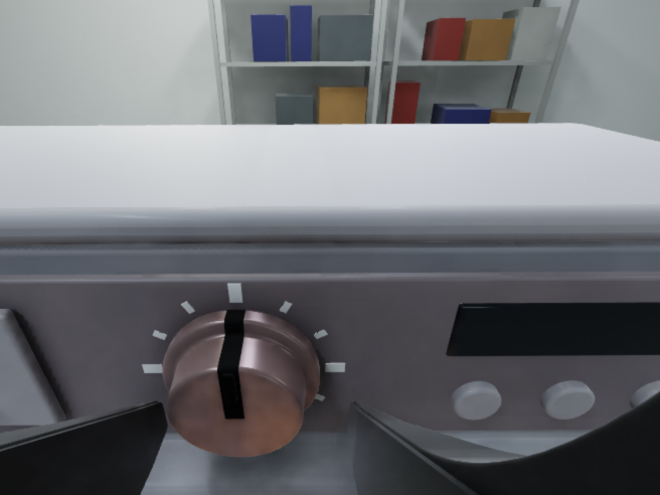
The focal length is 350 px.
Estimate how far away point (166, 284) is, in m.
0.10
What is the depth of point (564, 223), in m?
0.09
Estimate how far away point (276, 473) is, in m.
0.13
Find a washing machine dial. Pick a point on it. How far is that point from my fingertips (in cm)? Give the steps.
Where the fingertips would meet: pixel (256, 413), depth ≈ 11.3 cm
Washing machine dial: pixel (239, 354), depth ≈ 9.4 cm
Ahead = object depth - fingertip depth = 9.4 - 11.3 = -1.9 cm
Right of the fingertips ≈ -0.2 cm
Down from the fingertips ≈ -2.4 cm
Distance = √(ahead² + right² + down²) = √((-1.9)² + (-0.2)² + (-2.4)²) = 3.1 cm
